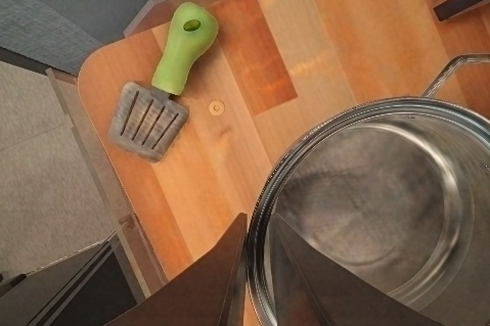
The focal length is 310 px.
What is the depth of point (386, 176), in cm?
12.5
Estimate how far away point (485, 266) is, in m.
0.115
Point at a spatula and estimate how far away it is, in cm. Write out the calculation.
Location: (184, 47)
Endpoints: (130, 152), (203, 8)
Size in pixels = √((203 − 130)² + (152 − 8)²) = 161 px
Real size ≈ 8.3 cm
Depth = focal length × real size / size in pixels = 310 × 8.3 / 161 = 16.0 cm
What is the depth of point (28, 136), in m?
0.662
